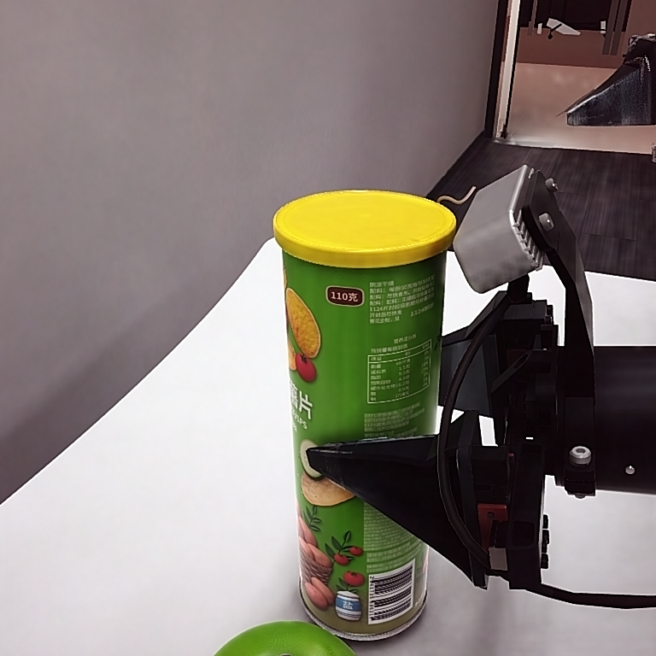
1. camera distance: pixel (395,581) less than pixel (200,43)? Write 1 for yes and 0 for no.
1
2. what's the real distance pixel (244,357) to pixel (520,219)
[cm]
approximately 38 centimetres
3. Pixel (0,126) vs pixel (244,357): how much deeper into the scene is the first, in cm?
approximately 20 centimetres
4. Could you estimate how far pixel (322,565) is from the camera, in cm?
approximately 33 centimetres
